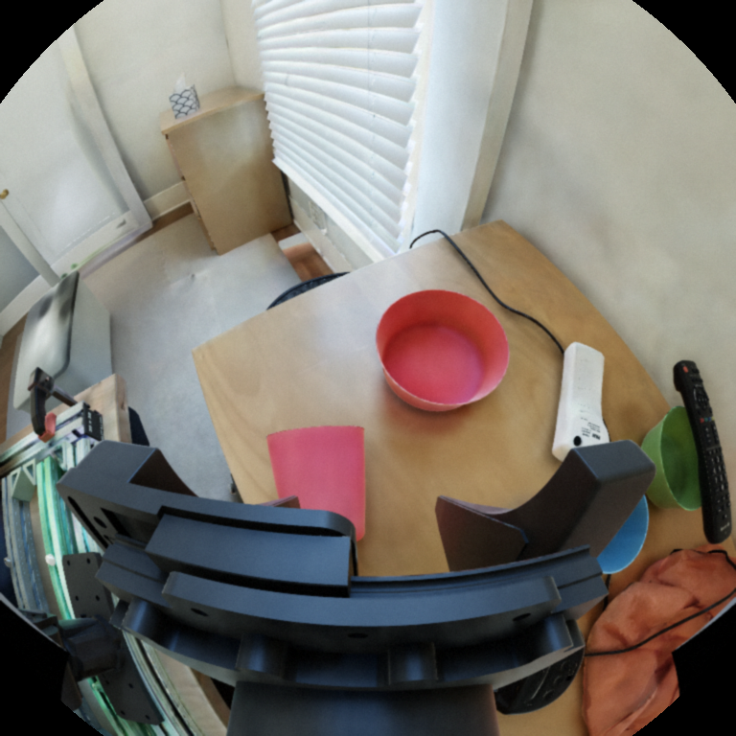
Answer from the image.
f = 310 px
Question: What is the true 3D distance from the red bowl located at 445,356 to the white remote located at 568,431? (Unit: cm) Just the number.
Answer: 14.2

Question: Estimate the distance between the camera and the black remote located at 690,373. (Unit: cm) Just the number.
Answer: 22.0

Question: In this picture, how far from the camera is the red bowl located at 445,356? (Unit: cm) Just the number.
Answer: 30.7

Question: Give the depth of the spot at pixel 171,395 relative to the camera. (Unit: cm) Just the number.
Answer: 110.3

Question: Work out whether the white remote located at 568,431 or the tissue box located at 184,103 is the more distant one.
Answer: tissue box

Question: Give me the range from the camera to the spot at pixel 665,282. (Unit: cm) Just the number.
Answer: 24.5

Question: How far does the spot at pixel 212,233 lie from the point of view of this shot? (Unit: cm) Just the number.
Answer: 134.2

